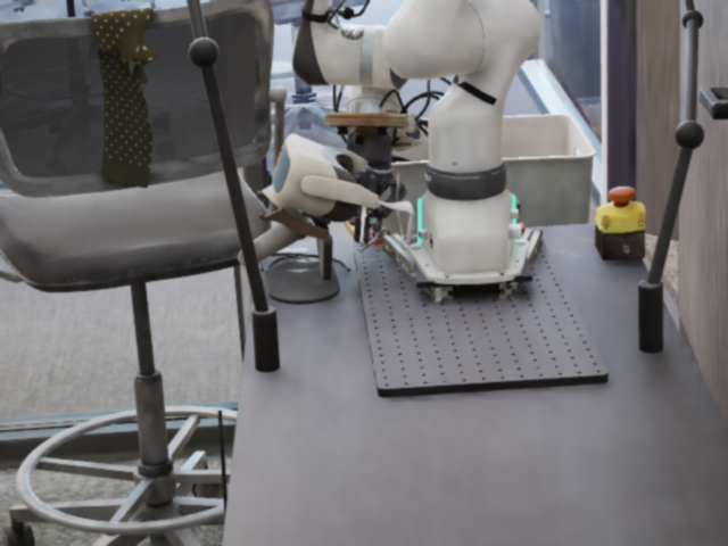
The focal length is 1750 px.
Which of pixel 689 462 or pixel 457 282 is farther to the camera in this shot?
pixel 457 282

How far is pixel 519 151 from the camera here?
3.261m

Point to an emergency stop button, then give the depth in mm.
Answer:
(626,241), 2721 mm

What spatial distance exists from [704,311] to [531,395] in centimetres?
122.0

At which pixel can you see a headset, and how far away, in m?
[299, 168], 2.555 m

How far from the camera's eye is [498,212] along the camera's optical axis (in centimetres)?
258.8

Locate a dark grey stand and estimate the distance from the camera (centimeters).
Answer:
(319, 289), 264.7 centimeters

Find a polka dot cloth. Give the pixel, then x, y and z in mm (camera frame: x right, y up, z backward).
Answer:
(124, 150), at (-378, 193, -2756)

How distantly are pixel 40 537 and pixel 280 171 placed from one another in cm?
129.0

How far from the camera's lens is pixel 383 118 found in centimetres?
272.1

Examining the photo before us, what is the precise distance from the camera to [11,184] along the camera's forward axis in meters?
2.798

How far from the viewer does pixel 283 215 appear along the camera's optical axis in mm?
2587

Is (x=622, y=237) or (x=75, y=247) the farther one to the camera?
(x=75, y=247)

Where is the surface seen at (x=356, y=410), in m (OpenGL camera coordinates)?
(-0.009, -0.176, -2.245)

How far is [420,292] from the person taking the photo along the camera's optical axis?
260.0 cm

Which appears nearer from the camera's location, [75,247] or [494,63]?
[494,63]

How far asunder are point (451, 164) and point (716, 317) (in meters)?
0.876

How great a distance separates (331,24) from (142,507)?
1.122 meters

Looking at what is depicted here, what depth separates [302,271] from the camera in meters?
2.725

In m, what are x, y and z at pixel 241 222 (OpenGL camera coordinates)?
(-0.162, 0.067, -2.322)

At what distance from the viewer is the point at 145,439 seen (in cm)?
321.1
